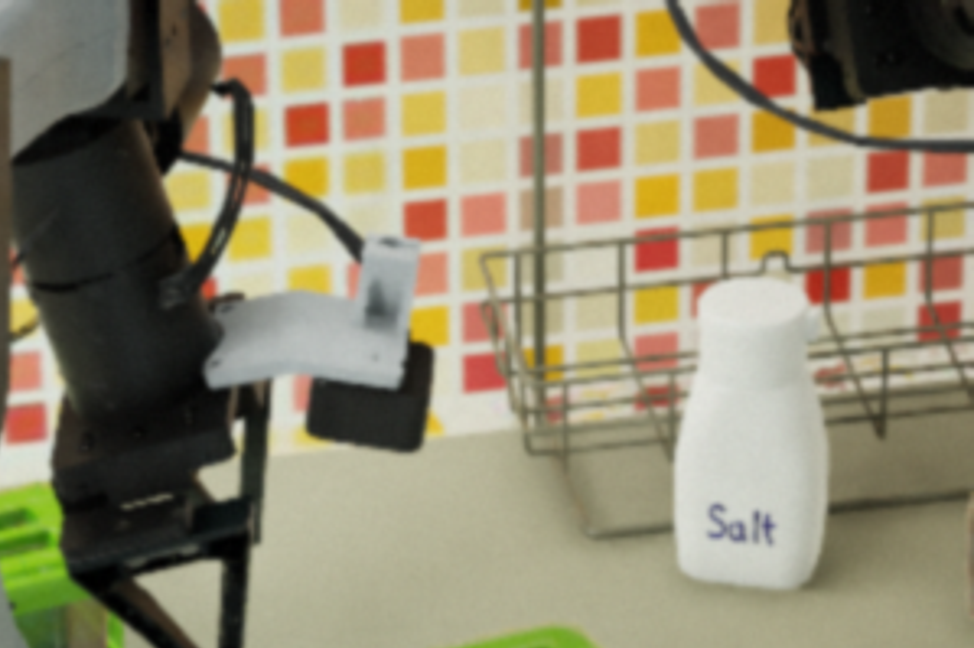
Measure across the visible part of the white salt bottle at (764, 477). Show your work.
True size ≈ 6.1 cm
Opposite edges: (674, 477), (827, 477)
Size in pixels = 827 − 674 = 153 px
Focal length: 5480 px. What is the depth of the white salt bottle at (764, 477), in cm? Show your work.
Depth = focal length × true size ÷ size in pixels = 5480 × 6.1 ÷ 153 = 218.5 cm
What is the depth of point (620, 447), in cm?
225.8
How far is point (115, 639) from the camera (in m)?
2.14
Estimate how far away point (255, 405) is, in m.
1.94
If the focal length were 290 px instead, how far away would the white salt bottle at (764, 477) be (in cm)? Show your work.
Depth = focal length × true size ÷ size in pixels = 290 × 6.1 ÷ 153 = 11.6 cm
